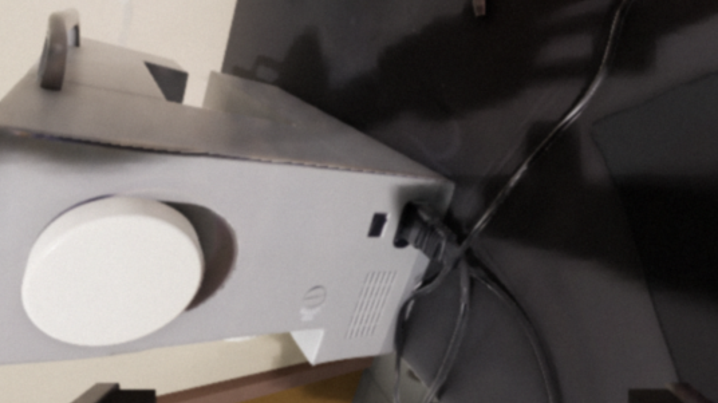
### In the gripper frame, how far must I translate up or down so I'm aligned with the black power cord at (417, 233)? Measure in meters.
Down by 0.015 m.

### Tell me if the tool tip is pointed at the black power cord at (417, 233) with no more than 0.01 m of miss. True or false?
False.

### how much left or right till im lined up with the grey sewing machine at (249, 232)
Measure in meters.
Left by 0.085 m.

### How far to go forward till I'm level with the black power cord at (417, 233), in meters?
0.199 m.

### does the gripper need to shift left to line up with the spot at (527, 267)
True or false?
False.

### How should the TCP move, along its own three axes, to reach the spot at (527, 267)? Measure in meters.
Right by 0.093 m, down by 0.032 m, forward by 0.174 m.

